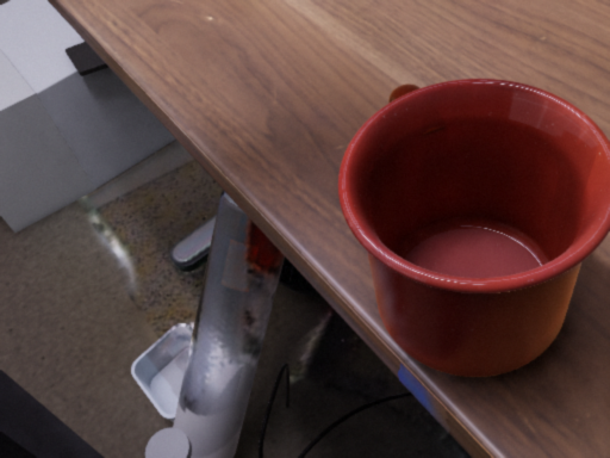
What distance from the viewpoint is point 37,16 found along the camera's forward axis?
1529 millimetres

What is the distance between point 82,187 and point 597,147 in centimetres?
147.2

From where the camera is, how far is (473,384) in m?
0.278

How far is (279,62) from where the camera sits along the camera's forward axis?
41.6cm

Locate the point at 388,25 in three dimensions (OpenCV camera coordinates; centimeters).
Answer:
(5.1, -12.2, 41.9)

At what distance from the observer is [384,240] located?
29.4cm

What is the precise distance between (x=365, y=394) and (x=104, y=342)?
519 millimetres

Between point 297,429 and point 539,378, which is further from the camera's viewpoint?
point 297,429

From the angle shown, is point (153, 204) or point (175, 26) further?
point (153, 204)

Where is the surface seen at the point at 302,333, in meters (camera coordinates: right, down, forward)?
(-0.006, 0.193, 1.293)

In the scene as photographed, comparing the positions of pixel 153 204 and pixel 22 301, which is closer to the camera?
pixel 22 301

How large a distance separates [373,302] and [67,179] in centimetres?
136.0

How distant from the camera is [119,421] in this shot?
1.248m

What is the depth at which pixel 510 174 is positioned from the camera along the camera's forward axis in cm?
28.6

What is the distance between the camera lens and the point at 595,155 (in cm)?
23.8

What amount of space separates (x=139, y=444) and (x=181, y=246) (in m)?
0.399

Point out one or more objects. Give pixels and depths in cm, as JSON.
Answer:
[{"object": "red cup", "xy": [466, 183], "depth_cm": 29.9}]

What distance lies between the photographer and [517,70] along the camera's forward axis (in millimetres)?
379
